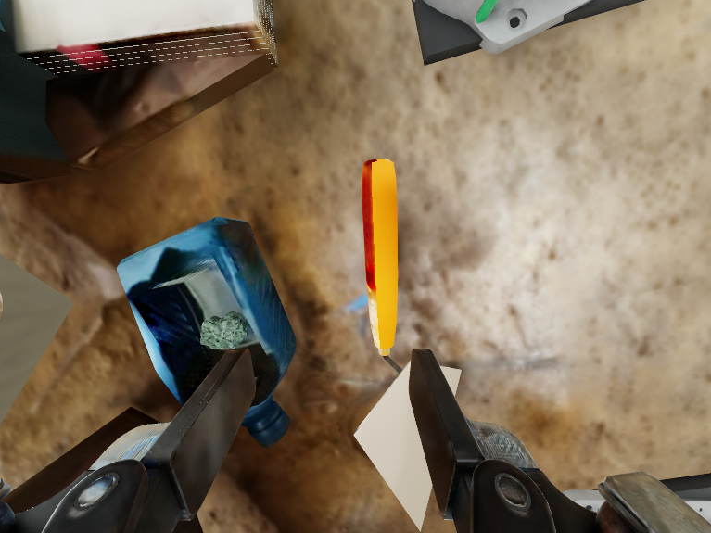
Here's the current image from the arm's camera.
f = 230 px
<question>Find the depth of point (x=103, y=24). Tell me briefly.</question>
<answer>About 6.7 inches.</answer>
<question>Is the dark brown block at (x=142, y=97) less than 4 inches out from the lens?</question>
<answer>no</answer>
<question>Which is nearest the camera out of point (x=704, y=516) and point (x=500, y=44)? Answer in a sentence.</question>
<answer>Point (x=500, y=44) is closest.</answer>
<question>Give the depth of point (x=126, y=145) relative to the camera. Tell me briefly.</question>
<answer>Looks like 8.4 inches.</answer>
